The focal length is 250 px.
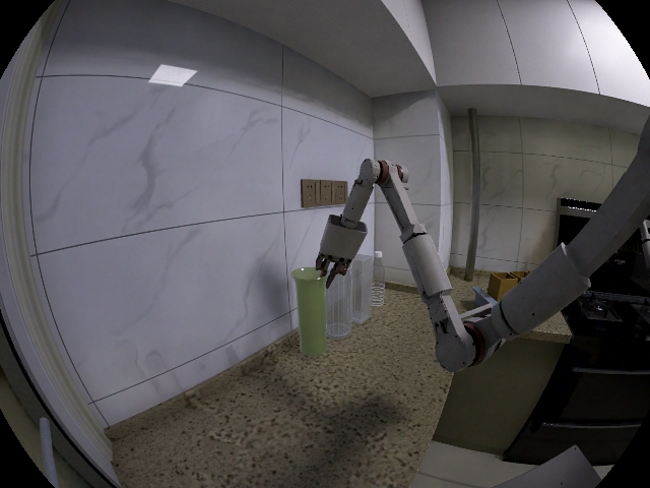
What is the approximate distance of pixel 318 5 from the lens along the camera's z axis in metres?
0.40

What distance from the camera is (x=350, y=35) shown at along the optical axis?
0.54 metres

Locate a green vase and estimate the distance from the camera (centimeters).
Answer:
[311,332], 63.1 centimeters

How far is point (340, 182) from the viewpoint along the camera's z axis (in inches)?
34.85

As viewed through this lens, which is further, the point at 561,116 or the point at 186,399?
the point at 561,116

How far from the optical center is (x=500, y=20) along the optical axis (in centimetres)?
57.1

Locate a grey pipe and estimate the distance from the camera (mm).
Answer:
(472,249), 1158 mm

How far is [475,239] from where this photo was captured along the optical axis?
1144mm

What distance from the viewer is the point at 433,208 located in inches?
39.22

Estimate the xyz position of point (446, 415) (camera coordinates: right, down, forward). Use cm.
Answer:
(59.5, 83.9, 92.9)

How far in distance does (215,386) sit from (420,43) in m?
1.24

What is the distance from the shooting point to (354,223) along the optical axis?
0.52m

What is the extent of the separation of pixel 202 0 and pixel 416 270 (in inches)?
28.02

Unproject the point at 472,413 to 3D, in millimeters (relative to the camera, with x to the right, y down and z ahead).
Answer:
(695, 795, 846)

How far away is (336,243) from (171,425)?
56.4 cm

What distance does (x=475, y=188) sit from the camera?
1093mm

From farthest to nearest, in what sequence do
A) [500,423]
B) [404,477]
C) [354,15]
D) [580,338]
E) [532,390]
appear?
[500,423] > [532,390] > [580,338] > [354,15] > [404,477]

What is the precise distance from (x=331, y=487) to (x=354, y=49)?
1.07 meters

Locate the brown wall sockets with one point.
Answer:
[328,188]

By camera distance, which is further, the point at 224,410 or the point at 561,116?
the point at 561,116
